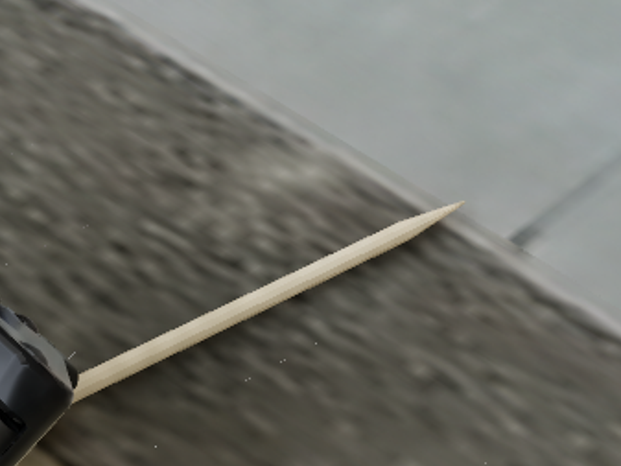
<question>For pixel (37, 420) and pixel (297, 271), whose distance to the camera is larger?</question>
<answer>pixel (297, 271)</answer>
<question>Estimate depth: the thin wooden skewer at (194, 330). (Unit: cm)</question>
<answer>59.7</answer>
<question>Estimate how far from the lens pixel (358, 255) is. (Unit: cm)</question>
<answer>61.7</answer>
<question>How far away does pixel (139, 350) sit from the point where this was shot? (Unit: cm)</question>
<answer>59.2</answer>
